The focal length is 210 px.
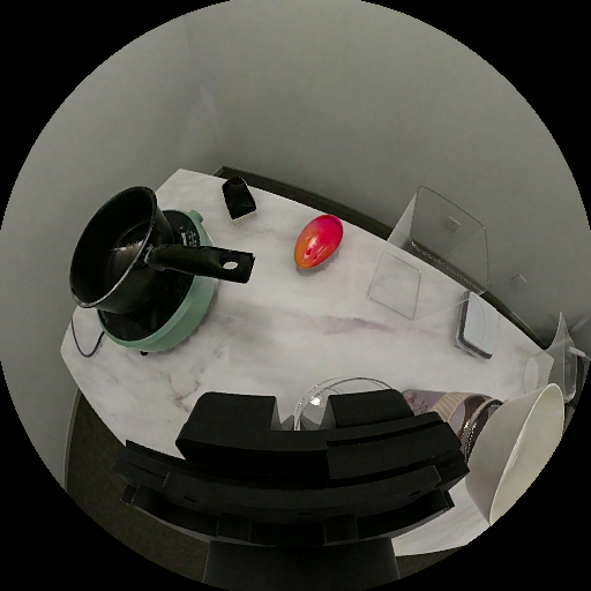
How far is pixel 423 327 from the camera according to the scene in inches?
12.62

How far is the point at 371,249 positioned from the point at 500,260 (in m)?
1.195

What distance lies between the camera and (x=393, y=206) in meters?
1.046

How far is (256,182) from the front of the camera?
4.561ft

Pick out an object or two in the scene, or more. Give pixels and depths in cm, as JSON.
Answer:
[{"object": "clear square container", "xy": [414, 284], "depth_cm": 22.5}, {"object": "black saucepan", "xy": [122, 272], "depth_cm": 28.0}]

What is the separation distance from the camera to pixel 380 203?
1.085 metres

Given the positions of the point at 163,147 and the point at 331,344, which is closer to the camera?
the point at 331,344

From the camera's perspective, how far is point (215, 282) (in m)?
0.326

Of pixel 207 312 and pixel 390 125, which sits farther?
pixel 390 125

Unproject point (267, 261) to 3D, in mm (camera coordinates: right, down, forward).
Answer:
(-50, -60, 360)

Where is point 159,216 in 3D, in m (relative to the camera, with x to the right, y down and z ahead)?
(-0.193, -0.112, 0.238)

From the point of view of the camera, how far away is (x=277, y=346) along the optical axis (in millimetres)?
312

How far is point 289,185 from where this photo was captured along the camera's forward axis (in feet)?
4.310

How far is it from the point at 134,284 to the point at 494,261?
1582 millimetres

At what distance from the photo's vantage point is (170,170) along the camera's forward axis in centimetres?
100.3

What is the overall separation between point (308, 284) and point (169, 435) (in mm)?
365

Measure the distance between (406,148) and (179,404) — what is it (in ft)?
3.889

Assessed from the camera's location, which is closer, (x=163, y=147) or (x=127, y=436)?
(x=127, y=436)
